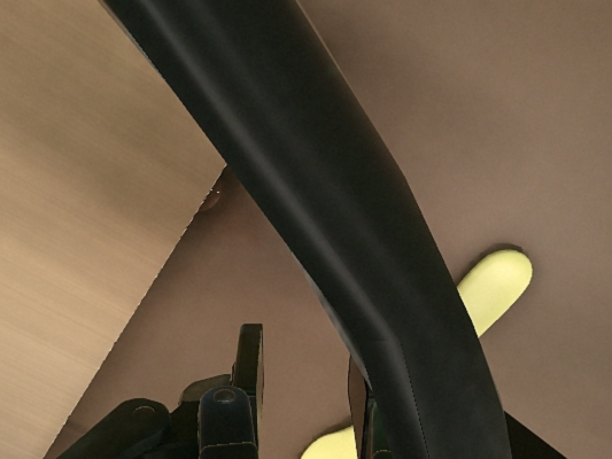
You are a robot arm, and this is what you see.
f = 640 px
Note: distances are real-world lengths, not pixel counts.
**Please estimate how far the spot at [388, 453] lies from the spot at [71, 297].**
160 mm

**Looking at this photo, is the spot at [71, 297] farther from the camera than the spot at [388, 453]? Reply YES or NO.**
YES

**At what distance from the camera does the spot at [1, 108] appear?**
213 mm

